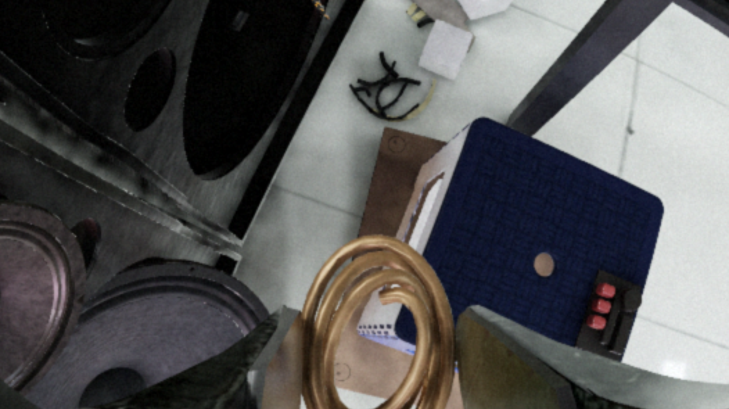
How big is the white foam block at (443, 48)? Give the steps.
Real size ~ 6.8 cm
Edge pixels: (426, 41), (464, 57)
Size in pixels = sqrt((464 - 426)**2 + (57 - 41)**2) = 41 px
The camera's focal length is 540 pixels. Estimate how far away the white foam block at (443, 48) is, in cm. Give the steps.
Depth = focal length * real size / size in pixels = 540 * 6.8 / 41 = 89.6 cm
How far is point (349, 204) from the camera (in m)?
0.888
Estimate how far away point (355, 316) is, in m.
0.783
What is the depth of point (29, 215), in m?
0.257
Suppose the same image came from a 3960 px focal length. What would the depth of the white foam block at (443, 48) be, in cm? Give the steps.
Depth = focal length * real size / size in pixels = 3960 * 6.8 / 41 = 656.8 cm
